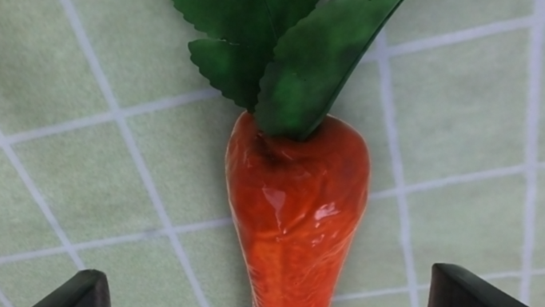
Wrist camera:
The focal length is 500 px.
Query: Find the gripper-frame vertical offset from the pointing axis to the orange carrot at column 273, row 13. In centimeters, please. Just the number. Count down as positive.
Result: -6.4
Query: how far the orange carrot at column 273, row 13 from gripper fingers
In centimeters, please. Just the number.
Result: 6.9
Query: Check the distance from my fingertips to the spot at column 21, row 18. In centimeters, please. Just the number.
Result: 9.9
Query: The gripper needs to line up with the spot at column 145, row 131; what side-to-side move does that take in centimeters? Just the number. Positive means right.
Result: -3.7
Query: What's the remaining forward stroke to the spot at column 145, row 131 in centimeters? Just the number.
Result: 4.7
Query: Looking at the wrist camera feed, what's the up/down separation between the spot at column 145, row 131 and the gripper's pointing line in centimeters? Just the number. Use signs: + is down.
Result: -2.8
